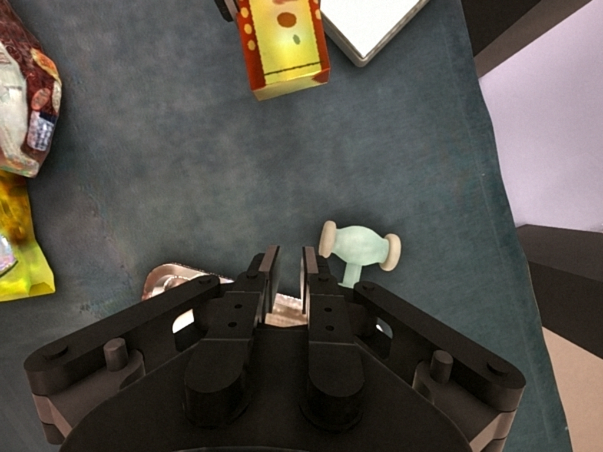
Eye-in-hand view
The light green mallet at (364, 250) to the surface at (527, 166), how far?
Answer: approximately 0.641 meters
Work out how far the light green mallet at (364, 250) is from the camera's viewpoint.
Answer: approximately 0.232 meters
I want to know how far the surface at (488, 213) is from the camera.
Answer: approximately 0.263 meters
